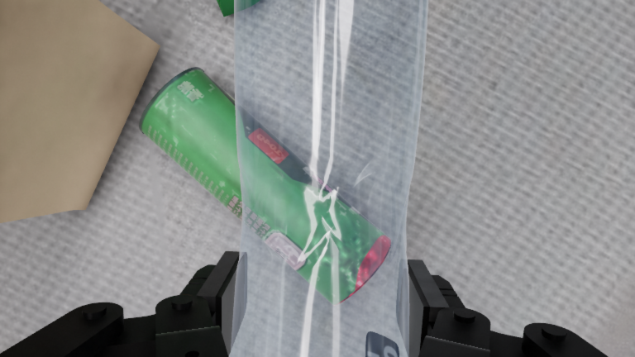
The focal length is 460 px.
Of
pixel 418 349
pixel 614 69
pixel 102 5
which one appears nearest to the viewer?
pixel 418 349

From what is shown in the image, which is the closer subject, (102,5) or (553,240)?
(102,5)

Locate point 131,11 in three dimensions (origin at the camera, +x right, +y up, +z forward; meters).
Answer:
(-0.159, 0.142, 0.392)

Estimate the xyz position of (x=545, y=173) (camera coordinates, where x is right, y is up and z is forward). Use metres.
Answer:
(0.193, 0.005, 0.392)

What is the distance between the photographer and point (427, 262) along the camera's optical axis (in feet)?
1.290

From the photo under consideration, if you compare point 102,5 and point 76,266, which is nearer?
point 102,5

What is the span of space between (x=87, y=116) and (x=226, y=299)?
0.259 m

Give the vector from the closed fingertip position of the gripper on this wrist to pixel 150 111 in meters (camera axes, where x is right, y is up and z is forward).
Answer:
(-0.120, 0.083, 0.177)

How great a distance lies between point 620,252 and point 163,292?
39.1 cm

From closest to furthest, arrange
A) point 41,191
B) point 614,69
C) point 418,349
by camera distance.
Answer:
point 418,349, point 41,191, point 614,69

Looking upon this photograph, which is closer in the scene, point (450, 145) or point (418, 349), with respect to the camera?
point (418, 349)

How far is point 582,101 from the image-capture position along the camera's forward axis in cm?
39.1

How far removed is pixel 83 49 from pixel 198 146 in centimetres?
9.3

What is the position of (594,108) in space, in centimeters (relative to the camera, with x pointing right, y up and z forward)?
(23.4, 5.9, 39.1)

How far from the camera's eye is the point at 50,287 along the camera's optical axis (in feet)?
1.298

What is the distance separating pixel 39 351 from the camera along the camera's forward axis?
0.089 m

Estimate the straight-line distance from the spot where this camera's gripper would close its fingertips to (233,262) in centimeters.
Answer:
3.1

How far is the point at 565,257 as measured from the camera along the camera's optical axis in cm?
39.2

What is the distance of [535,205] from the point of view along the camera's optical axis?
392 mm

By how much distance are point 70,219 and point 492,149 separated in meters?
0.365

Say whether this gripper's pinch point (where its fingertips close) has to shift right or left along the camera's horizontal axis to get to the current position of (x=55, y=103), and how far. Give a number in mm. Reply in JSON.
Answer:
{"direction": "left", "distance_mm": 163}

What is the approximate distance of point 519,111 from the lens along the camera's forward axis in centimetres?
39.1

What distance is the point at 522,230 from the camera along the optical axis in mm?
392

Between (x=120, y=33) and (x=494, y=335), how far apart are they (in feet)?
1.014

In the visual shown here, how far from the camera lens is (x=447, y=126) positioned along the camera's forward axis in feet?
1.285

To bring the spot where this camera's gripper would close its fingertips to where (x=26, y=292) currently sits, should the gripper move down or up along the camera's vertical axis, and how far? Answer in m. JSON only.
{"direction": "down", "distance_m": 0.062}

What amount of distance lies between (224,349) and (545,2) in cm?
41.3
